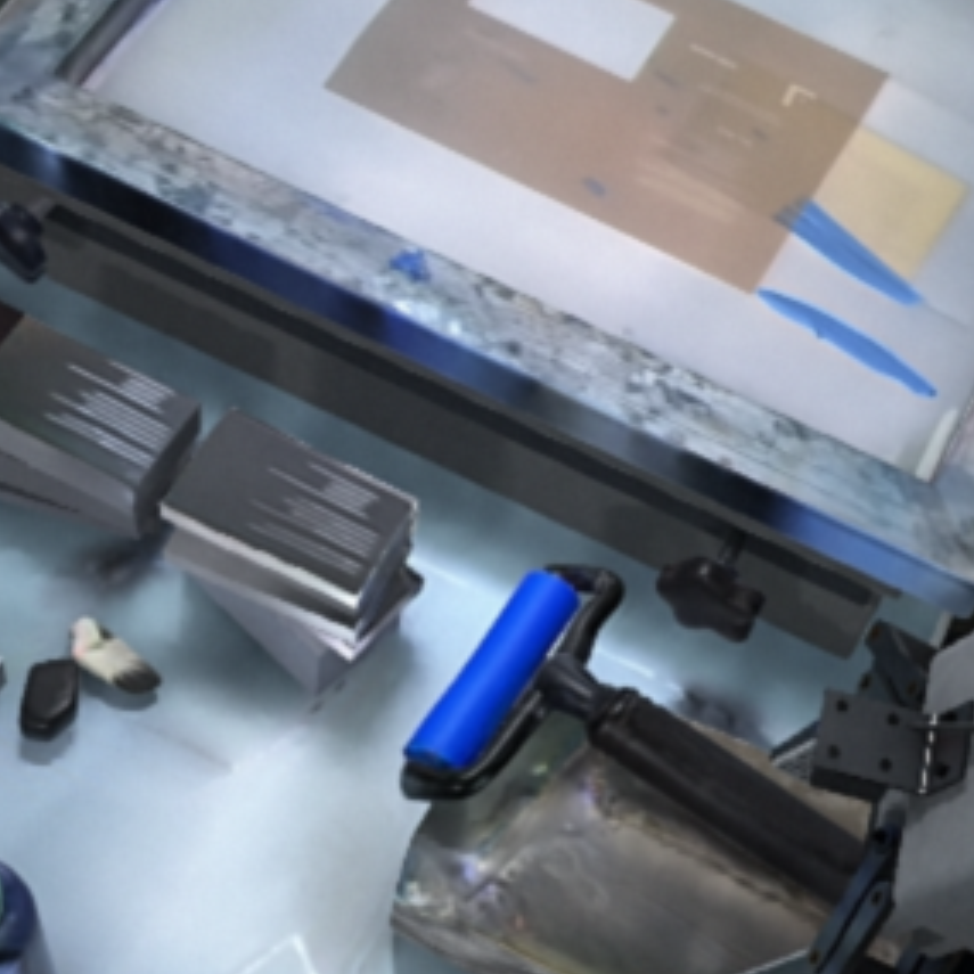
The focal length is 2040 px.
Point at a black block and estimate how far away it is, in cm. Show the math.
Position in the image: (49, 678)
Edges: (44, 744), (54, 660)
Apparent size = √((54 − 44)² + (744 − 660)²) = 85 px
Physical size ≈ 3.6 cm
Distance = focal length × physical size ÷ apparent size = 2040 × 3.6 ÷ 85 = 86.4 cm
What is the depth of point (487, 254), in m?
0.910
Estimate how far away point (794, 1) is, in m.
1.014
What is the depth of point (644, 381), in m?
0.856
